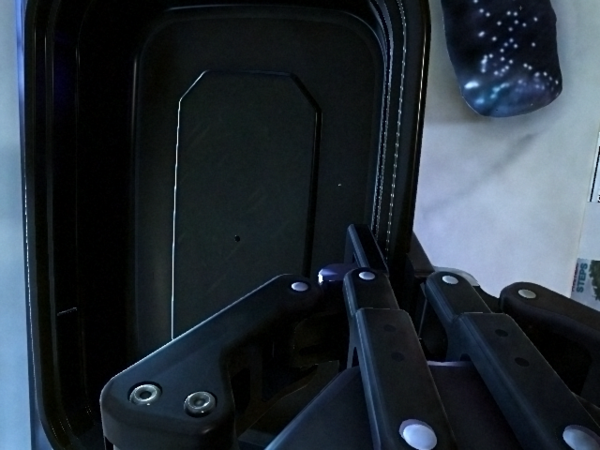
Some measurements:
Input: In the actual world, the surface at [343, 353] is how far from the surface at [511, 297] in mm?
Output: 44
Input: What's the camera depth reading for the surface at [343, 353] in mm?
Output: 126
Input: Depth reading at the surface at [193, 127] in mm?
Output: 207
